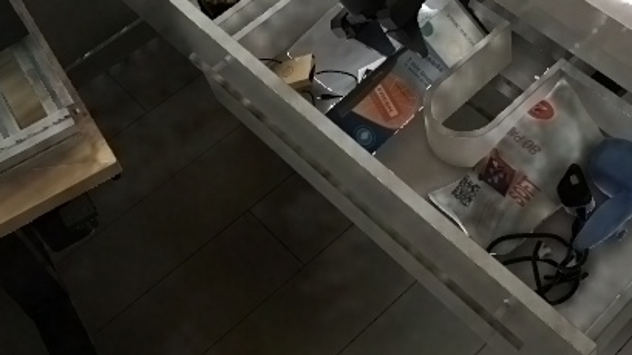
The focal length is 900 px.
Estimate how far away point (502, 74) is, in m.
1.43
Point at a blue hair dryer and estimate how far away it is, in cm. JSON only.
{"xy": [625, 162], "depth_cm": 119.1}
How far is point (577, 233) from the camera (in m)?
1.20
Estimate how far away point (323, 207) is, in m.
1.99
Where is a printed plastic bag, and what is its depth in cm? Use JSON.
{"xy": [536, 144], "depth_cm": 121.8}
